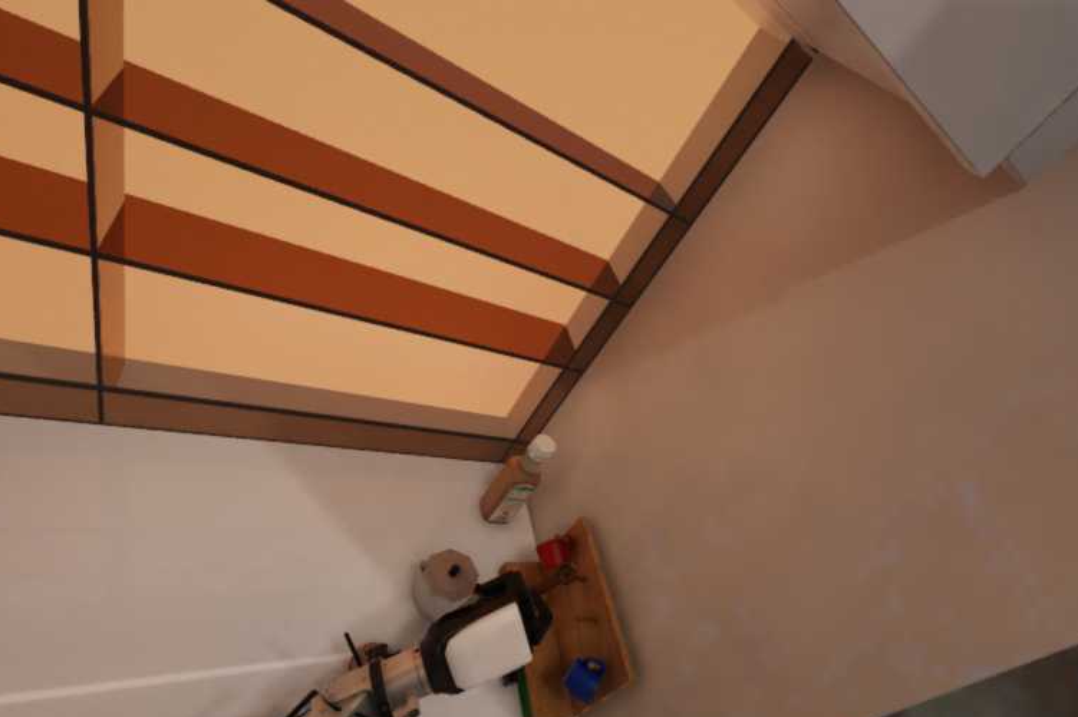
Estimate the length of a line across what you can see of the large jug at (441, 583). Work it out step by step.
True size ≈ 9.6 cm
Edges: (412, 596), (476, 569)
Size in pixels = √((476 − 412)² + (596 − 569)²) = 69 px
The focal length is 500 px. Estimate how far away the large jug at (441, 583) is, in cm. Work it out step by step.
Depth = focal length × true size / size in pixels = 500 × 9.6 / 69 = 69.6 cm
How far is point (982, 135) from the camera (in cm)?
33.8
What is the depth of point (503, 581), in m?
0.595
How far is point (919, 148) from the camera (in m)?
0.460
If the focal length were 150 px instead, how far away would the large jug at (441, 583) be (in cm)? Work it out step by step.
Depth = focal length × true size / size in pixels = 150 × 9.6 / 69 = 20.9 cm
